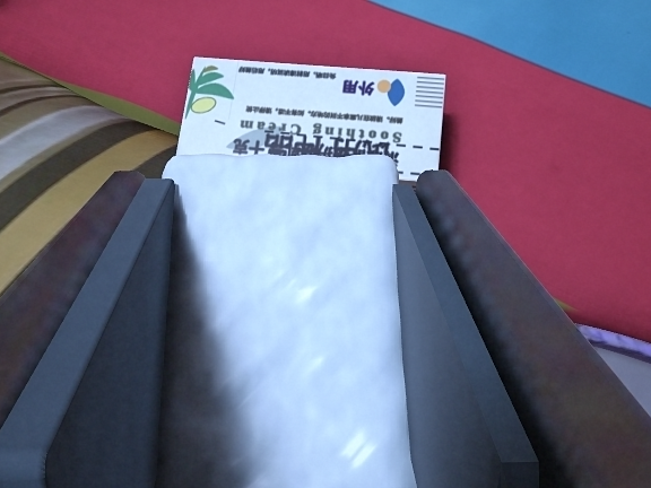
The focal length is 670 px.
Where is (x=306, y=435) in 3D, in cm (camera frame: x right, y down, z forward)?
(-0.2, 1.8, 6.4)

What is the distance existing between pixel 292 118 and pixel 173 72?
5.8 cm

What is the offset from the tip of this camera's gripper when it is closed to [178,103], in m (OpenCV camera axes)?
(-0.044, -0.049, 0.143)

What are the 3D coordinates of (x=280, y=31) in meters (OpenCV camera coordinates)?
(-0.015, -0.071, 0.221)

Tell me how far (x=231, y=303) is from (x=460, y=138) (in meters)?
0.153

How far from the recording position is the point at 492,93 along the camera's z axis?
0.208 meters

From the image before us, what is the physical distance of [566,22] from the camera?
21.2 centimetres

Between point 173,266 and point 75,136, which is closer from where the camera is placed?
point 173,266

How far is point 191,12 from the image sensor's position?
224 millimetres

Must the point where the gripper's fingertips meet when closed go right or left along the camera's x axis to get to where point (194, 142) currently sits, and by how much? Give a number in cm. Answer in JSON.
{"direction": "left", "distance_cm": 3.2}

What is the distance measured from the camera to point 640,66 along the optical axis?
0.678 ft

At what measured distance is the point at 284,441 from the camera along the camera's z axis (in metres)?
0.063

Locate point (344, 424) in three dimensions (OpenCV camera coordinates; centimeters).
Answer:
(0.2, 1.7, 6.4)

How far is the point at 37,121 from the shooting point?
0.598ft

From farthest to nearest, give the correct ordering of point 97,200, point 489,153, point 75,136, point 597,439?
point 489,153
point 75,136
point 97,200
point 597,439

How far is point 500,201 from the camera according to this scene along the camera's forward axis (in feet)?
0.656

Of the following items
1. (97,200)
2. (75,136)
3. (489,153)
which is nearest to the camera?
(97,200)

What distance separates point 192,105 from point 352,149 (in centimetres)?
4.7

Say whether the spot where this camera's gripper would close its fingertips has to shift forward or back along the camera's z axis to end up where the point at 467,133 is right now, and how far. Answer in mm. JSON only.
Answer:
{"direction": "forward", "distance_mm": 128}

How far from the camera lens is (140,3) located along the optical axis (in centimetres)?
22.6

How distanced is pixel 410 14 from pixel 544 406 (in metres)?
0.199

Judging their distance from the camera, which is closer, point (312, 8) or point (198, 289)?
point (198, 289)

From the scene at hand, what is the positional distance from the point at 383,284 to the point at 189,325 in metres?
0.020

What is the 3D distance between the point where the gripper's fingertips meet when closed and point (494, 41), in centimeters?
16.2

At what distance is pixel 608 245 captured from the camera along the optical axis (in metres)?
0.192

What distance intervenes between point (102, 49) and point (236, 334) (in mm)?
188

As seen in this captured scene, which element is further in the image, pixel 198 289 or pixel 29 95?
pixel 29 95
